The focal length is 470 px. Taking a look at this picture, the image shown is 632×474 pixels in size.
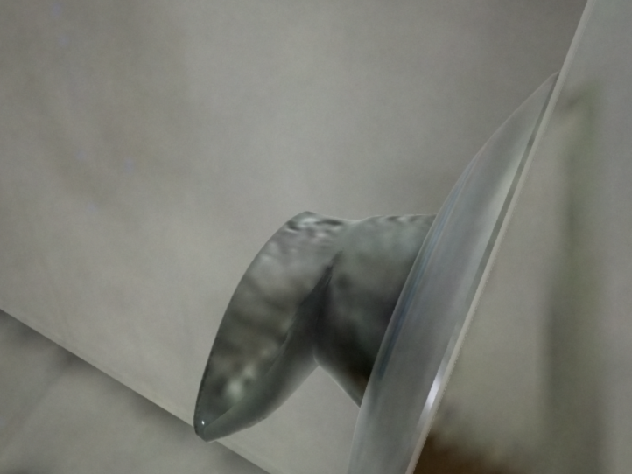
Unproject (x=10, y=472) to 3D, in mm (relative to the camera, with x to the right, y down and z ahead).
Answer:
(-718, 555, 1093)

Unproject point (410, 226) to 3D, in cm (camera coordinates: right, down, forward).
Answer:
(3.0, -0.3, 15.2)

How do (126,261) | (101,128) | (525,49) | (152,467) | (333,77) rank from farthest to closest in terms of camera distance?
(152,467), (126,261), (101,128), (333,77), (525,49)

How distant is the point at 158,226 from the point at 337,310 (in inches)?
30.07

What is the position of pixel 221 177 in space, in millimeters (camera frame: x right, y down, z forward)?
(-142, -89, 705)

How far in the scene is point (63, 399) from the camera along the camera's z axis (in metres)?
1.254

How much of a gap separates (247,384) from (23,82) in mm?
913

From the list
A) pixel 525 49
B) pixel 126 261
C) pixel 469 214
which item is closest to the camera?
pixel 469 214

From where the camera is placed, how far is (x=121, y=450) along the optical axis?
3.779 feet

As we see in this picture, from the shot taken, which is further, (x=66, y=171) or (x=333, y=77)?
(x=66, y=171)

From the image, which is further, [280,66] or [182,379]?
[182,379]

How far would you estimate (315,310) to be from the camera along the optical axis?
148mm

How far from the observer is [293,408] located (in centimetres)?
94.5

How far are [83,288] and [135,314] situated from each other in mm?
172

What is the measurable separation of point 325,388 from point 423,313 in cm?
80.5

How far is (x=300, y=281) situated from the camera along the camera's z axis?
14.7 cm

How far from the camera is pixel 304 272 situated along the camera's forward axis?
0.491 feet

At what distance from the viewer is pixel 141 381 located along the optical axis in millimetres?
1262

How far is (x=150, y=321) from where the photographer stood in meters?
1.055

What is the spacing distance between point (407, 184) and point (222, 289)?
436 millimetres

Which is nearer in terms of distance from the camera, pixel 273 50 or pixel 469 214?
pixel 469 214

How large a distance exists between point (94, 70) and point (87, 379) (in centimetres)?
93.1

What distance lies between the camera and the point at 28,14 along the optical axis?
730 millimetres
